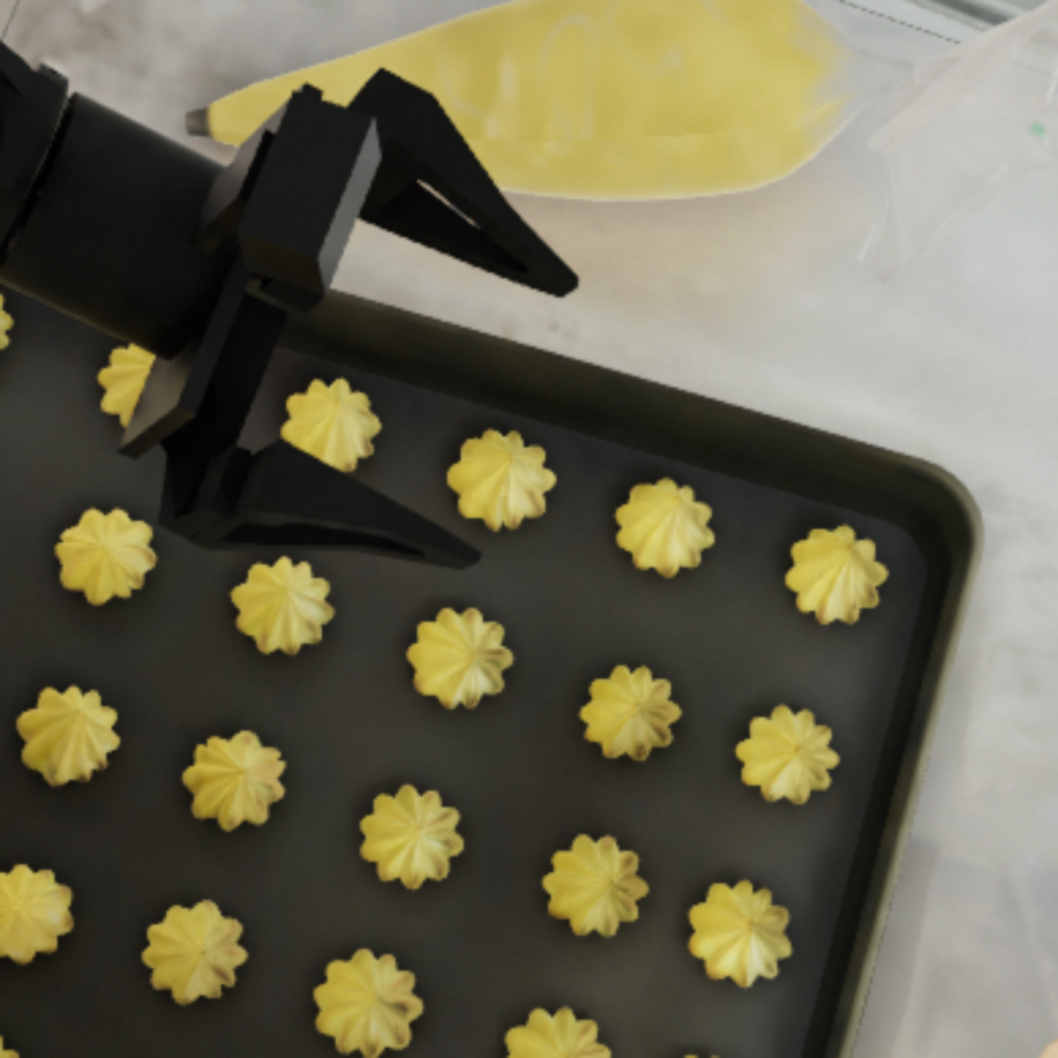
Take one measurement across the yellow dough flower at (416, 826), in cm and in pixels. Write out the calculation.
Actual size ≈ 3.3 cm
Edge pixels: (382, 879), (438, 794)
Size in pixels = √((438 − 382)² + (879 − 794)²) = 102 px
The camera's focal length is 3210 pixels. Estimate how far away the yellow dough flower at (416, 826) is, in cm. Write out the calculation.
Distance from the camera = focal length × actual size / size in pixels = 3210 × 3.3 / 102 = 103.9 cm
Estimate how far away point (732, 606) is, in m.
1.097
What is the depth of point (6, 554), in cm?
107.0
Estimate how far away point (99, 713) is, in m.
1.046
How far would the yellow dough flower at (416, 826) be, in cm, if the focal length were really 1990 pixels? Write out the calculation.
Distance from the camera = focal length × actual size / size in pixels = 1990 × 3.3 / 102 = 64.4 cm
